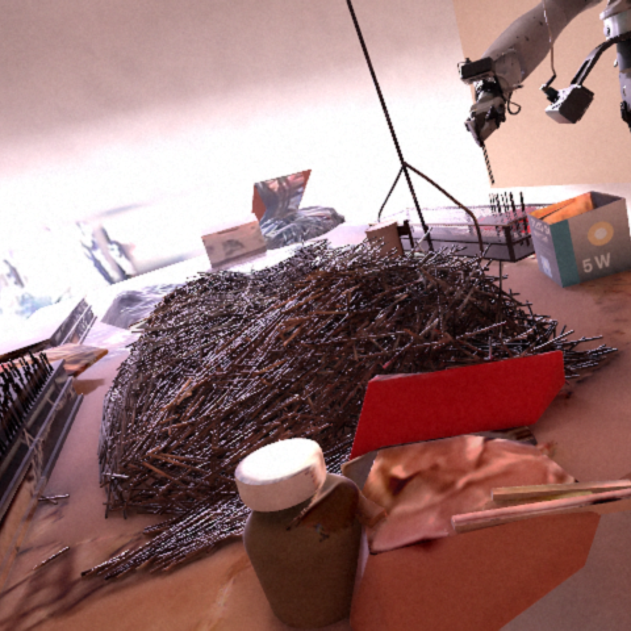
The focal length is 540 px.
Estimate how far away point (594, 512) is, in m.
0.378
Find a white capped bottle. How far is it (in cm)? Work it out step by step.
Position in the image: (303, 540)
Opposite edges: (258, 579), (361, 534)
Size in pixels = √((361 - 258)² + (579 - 534)²) = 112 px
Actual size ≈ 7.9 cm
Distance from the camera = focal length · actual size / size in pixels = 540 · 7.9 / 112 = 38.1 cm
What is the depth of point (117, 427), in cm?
71.7
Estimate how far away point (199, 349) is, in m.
0.757
